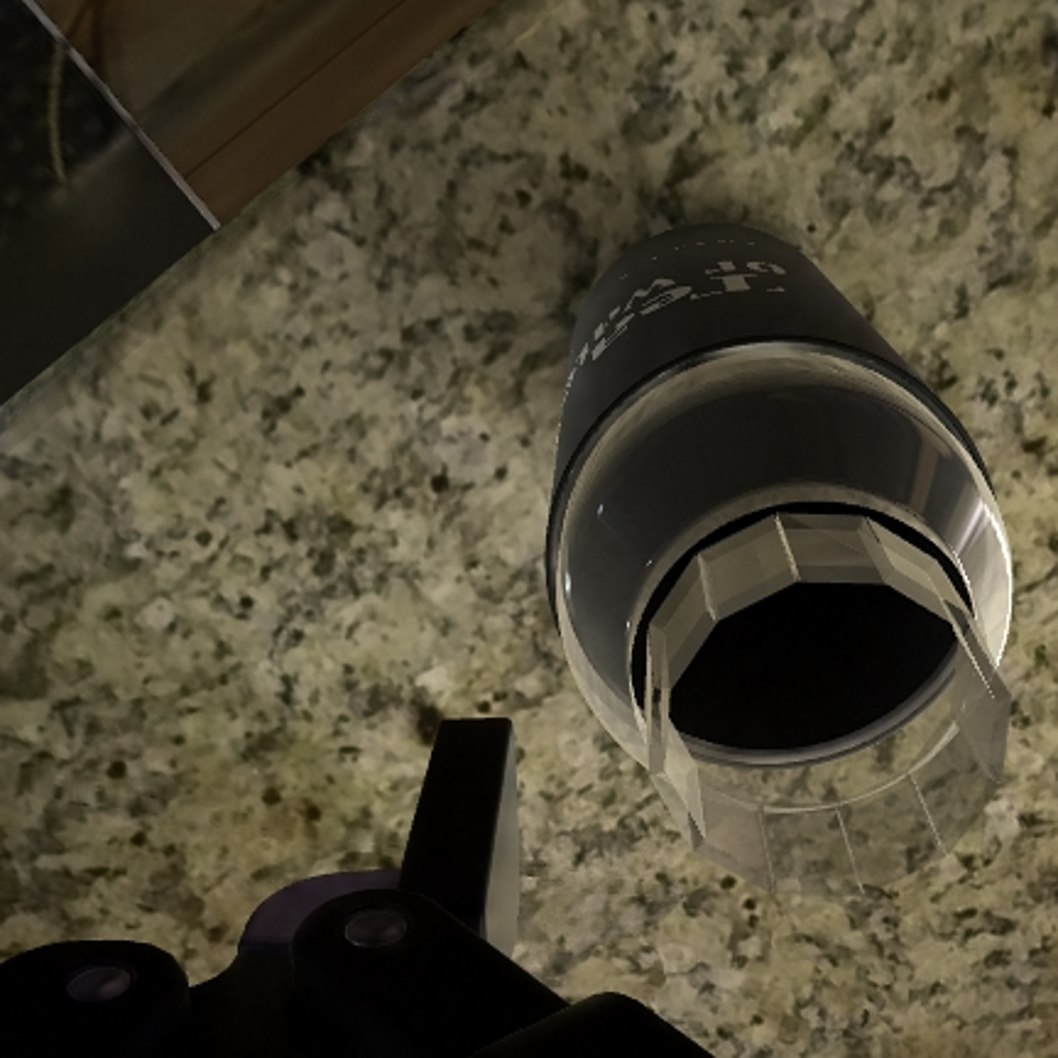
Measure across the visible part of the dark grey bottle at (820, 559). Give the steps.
Physical size ~ 7.2 cm
Edge pixels: (544, 559), (1010, 559)
Size in the image = 1010 - 544 = 466 px
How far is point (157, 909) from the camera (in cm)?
44.1
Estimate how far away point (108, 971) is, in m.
0.108
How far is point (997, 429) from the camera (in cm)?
41.0
